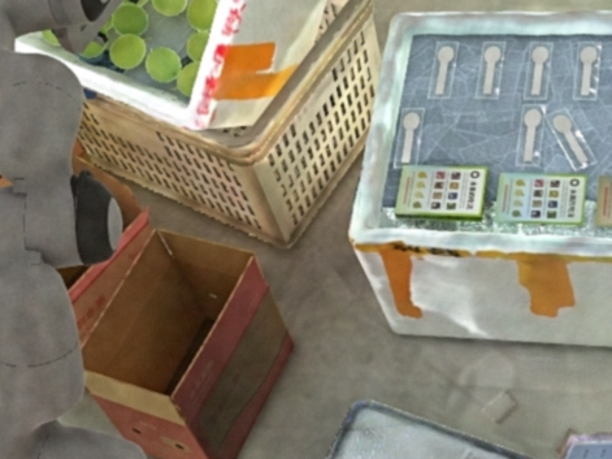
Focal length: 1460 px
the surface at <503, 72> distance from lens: 2.27 m
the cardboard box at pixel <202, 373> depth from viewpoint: 2.12 m
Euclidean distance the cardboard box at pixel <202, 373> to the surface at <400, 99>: 0.53 m
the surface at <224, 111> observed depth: 2.23 m
